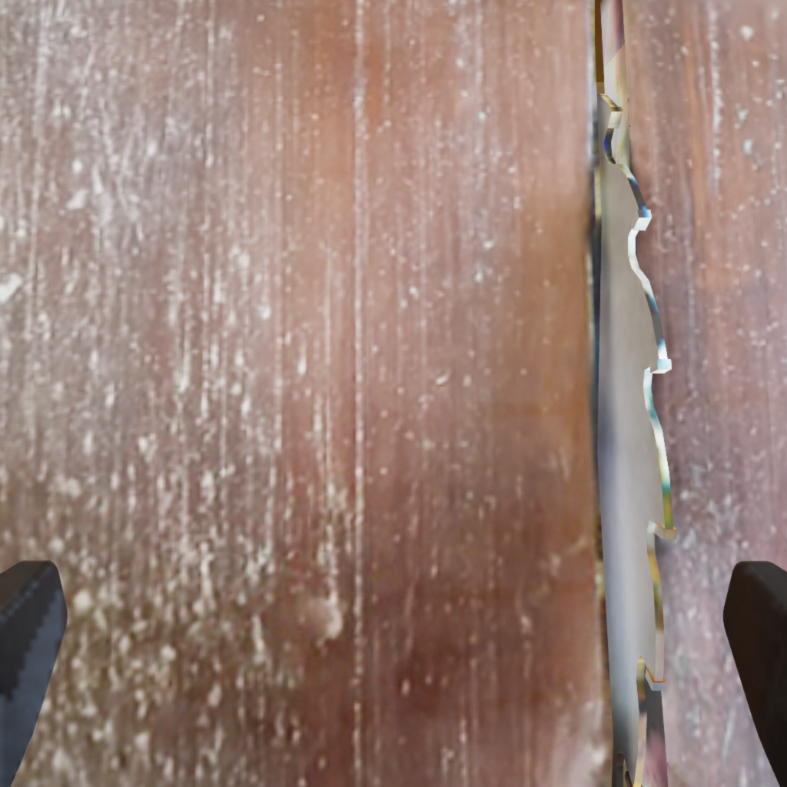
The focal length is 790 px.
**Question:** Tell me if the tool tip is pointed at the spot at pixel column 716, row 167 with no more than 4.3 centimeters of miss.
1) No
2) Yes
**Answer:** 1

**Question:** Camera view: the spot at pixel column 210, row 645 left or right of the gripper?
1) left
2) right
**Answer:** 1

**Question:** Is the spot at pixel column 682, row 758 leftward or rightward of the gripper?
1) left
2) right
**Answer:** 2

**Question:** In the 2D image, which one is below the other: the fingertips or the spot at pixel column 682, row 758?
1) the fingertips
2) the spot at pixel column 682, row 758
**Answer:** 2

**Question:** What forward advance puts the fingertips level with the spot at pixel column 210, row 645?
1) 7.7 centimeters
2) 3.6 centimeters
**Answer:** 1

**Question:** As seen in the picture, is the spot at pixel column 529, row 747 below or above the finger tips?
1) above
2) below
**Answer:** 2

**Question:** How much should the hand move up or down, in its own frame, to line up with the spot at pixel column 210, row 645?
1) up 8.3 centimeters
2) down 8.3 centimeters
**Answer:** 2

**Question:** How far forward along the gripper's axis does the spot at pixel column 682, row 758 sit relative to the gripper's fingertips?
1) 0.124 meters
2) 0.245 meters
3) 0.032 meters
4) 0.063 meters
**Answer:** 4

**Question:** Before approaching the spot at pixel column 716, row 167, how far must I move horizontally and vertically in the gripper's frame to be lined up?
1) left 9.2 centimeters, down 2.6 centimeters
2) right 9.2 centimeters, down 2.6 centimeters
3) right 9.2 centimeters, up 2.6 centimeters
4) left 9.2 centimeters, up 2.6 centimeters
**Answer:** 3

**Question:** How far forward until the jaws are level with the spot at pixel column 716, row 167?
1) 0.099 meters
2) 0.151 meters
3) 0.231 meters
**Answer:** 2

